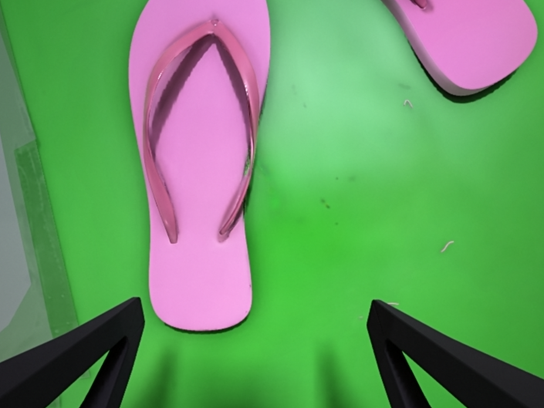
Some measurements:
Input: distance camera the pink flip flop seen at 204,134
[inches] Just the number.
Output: 7.5
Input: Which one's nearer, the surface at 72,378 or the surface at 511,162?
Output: surface at 72,378
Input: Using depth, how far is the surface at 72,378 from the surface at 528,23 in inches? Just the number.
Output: 12.2
